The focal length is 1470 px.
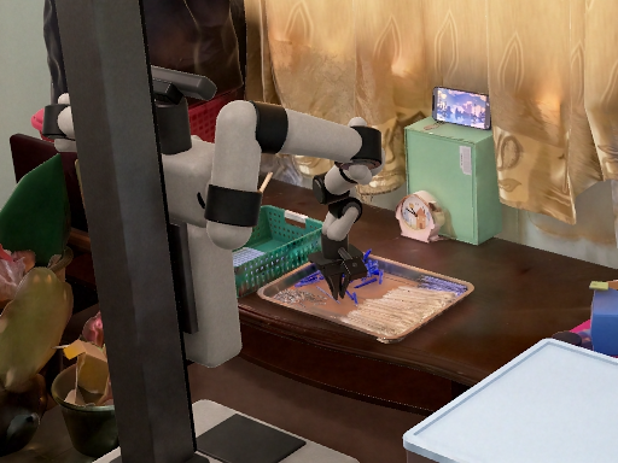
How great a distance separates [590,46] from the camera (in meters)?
2.93

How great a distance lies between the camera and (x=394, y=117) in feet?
11.02

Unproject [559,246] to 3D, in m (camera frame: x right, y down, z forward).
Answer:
(0.562, 0.034, 3.288)

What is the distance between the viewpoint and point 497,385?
244.8 cm

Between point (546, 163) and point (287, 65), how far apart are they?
2.385 ft

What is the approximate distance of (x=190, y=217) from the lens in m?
2.61

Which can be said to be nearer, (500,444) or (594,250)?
(500,444)

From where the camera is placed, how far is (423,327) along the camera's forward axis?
9.692 ft

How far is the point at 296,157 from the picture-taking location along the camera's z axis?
3.64 meters

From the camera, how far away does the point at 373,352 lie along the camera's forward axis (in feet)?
9.50

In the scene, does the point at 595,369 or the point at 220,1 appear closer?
the point at 595,369

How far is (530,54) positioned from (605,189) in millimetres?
339

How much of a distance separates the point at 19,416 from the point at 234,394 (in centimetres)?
49.3

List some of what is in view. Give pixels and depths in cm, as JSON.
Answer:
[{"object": "mint green box", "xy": [478, 211], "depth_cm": 327.4}, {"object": "shallow rectangular tray", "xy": [287, 281], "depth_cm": 316.7}, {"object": "phone", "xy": [450, 107], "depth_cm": 331.9}]

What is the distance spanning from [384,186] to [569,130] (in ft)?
1.71

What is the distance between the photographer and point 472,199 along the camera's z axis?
3.27m

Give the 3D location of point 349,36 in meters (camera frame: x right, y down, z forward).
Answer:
(0.095, -0.457, 3.434)

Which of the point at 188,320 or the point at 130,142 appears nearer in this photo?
the point at 130,142
